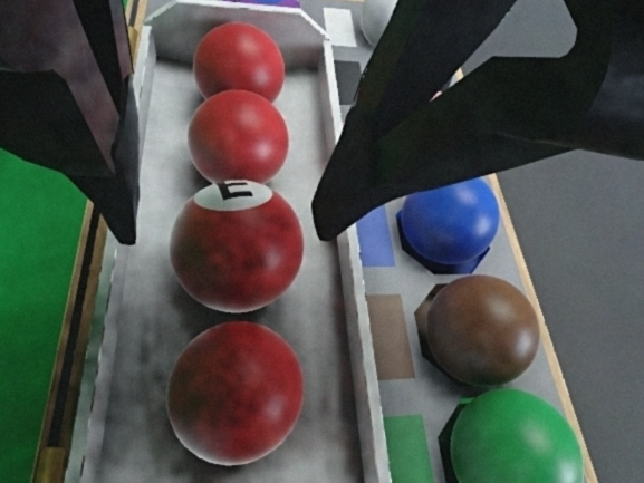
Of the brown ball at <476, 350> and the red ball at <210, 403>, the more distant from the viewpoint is the brown ball.
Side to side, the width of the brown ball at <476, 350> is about 2.8 centimetres.
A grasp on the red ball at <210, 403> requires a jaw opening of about 2.8 centimetres.
